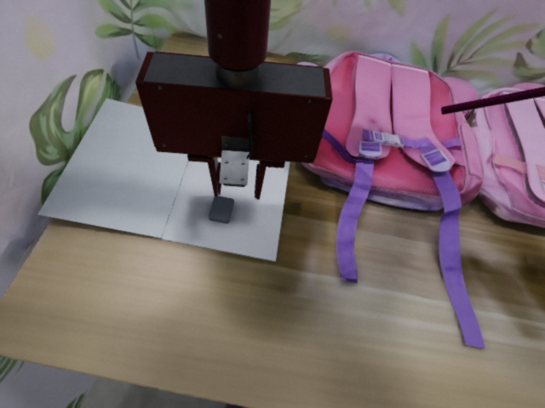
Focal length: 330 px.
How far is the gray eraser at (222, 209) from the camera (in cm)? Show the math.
True size ≈ 2.8 cm
Opposite edges: (211, 206), (231, 212)
Size in pixels = √((231 - 211)² + (212 - 206)²) = 21 px
Distance from the camera = focal length × true size / size in pixels = 330 × 2.8 / 21 = 44.0 cm
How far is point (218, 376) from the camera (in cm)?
35.5
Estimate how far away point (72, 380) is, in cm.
65.1
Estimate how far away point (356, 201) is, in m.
0.47
